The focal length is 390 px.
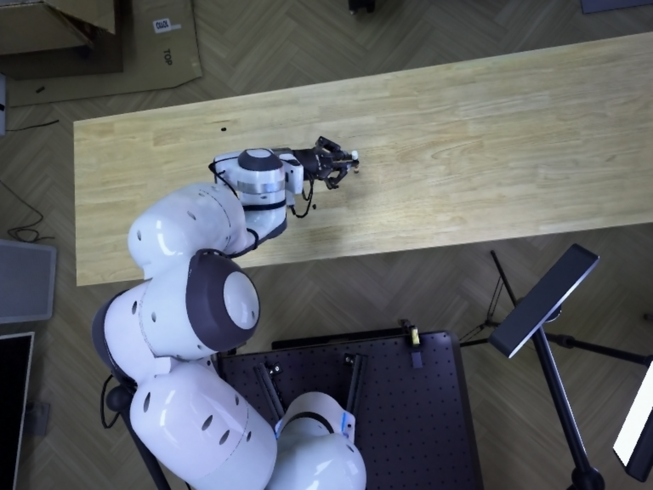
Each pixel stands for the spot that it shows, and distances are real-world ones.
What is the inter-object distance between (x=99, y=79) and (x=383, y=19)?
1.456 meters

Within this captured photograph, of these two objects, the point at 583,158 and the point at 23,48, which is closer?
the point at 583,158

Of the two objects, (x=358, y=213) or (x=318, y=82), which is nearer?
(x=358, y=213)

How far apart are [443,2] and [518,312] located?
1853mm

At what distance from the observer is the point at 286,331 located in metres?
1.758

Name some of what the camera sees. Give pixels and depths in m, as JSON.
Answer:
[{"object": "light stand", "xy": [608, 351], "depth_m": 0.821}, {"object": "flattened carton", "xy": [173, 54], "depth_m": 1.959}]

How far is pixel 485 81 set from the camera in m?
1.088

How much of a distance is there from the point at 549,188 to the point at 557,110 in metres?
0.219

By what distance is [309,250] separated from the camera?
3.559ft

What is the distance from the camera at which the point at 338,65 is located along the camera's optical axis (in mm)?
1873

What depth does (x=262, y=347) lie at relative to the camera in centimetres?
176.1

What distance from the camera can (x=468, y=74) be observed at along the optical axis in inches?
43.11

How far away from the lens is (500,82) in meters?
1.083

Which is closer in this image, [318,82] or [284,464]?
[284,464]

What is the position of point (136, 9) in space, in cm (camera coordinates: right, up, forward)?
(-98.0, 121.2, 200.9)

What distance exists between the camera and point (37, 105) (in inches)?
79.57

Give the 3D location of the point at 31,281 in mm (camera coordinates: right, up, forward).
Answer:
(-1331, -163, 1756)

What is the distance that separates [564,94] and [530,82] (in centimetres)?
9.4
